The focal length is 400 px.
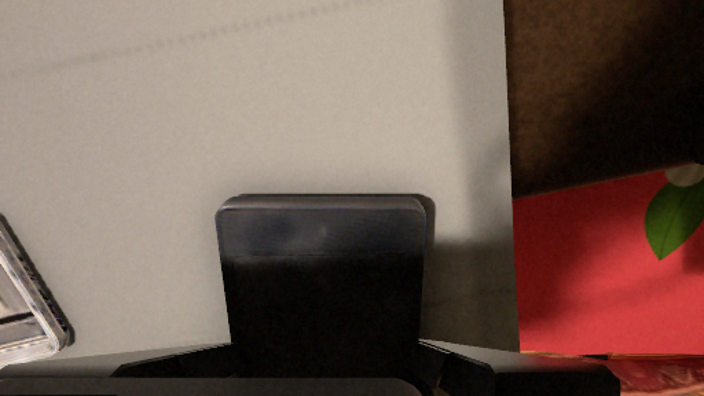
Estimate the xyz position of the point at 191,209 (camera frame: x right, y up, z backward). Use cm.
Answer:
(-4.9, -0.4, -12.4)

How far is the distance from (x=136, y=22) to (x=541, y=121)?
19.2 cm

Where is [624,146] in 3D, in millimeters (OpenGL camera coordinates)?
(149, 28, -221)

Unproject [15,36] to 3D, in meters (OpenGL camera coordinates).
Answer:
(-0.088, 0.042, -0.106)

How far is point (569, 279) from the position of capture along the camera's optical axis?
37.8cm

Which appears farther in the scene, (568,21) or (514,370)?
(568,21)

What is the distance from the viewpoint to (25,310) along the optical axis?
131 mm

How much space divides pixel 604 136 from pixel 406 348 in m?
0.172

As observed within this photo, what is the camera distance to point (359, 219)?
0.110 meters

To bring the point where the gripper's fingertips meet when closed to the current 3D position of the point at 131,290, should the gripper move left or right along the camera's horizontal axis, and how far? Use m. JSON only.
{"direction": "left", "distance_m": 0.065}

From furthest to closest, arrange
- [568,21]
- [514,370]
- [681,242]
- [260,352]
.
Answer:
[681,242], [568,21], [260,352], [514,370]

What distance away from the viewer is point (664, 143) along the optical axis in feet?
0.723

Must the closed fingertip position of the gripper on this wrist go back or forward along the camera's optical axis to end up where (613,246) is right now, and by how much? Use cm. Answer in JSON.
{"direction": "forward", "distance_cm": 22.1}

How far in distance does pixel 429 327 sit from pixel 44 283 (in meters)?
0.129

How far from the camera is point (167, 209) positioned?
12.3cm

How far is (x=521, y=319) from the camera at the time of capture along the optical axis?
15.52 inches

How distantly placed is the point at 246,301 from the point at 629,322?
41.2 cm

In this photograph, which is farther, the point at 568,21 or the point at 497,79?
the point at 568,21

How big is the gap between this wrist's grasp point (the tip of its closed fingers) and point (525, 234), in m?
0.277

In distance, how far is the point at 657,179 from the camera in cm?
33.3

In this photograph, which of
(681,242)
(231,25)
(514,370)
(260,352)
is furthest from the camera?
(681,242)

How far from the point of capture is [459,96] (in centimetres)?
11.2

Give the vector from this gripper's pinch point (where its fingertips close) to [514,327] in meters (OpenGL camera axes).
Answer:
(0.065, 0.012, -0.001)

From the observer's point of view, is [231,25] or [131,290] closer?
[231,25]

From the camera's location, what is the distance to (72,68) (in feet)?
0.357

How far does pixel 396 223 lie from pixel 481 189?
0.031 metres
